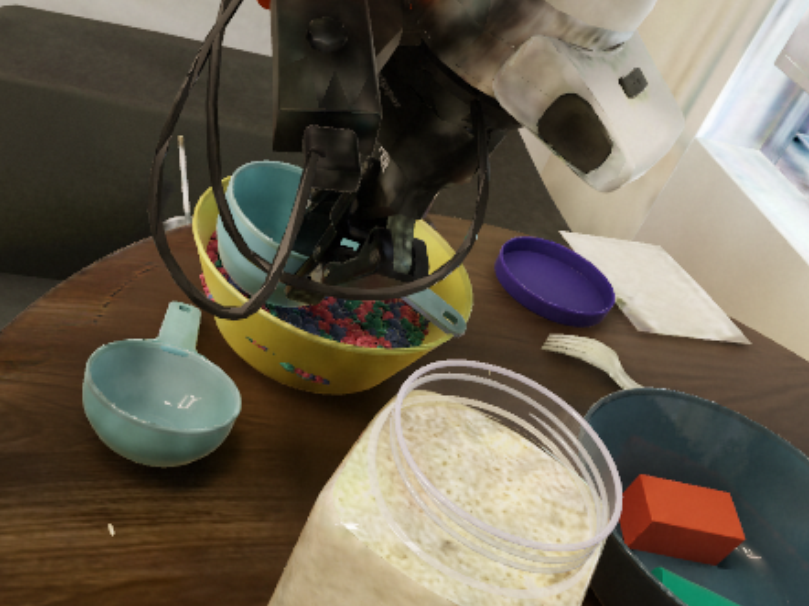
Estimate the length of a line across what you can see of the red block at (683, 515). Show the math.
True size: about 4.1 cm
Endpoints: (675, 558), (689, 485)
Apparent size = sqrt((689 - 675)^2 + (558 - 485)^2) = 74 px
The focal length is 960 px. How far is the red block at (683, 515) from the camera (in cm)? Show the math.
Depth = focal length * true size / apparent size = 960 * 4.1 / 74 = 53.2 cm
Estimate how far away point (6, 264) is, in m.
1.662
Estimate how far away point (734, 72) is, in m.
1.631
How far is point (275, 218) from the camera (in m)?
0.609
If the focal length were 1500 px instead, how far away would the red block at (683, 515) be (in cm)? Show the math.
Depth = focal length * true size / apparent size = 1500 * 4.1 / 74 = 83.1 cm
